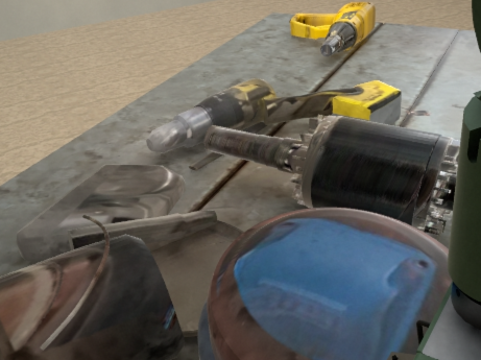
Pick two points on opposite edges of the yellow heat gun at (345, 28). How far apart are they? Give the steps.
Physical size: about 17.9 cm
Endpoints: (301, 37), (375, 22)
Size in pixels = sqrt((375 - 301)^2 + (37 - 22)^2) = 76 px
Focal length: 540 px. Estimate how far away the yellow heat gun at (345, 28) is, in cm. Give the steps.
Depth = focal length * physical size / size in pixels = 540 * 17.9 / 76 = 127.2 cm
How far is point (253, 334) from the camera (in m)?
0.414
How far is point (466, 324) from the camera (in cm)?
23.0
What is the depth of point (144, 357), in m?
0.457
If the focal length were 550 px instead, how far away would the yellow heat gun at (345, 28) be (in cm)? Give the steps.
Depth = focal length * physical size / size in pixels = 550 * 17.9 / 76 = 129.5 cm
